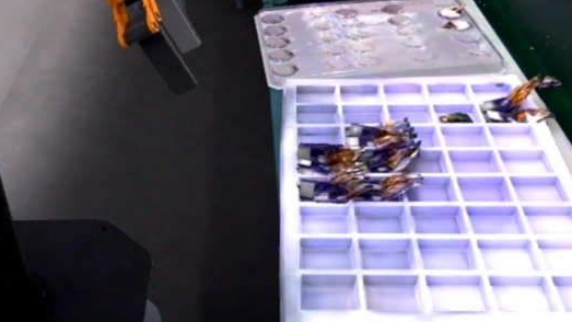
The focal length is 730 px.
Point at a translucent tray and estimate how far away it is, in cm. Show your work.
Pixel: (290, 38)
Endpoints: (260, 46), (483, 32)
Apparent span = √((483 − 260)² + (46 − 32)²) = 223 px
Real span ≈ 34.6 cm
Depth = focal length × real span ÷ apparent span = 730 × 34.6 ÷ 223 = 113.3 cm
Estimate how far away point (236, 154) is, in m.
2.251
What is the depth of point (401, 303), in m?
0.698
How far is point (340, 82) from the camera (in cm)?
102.9
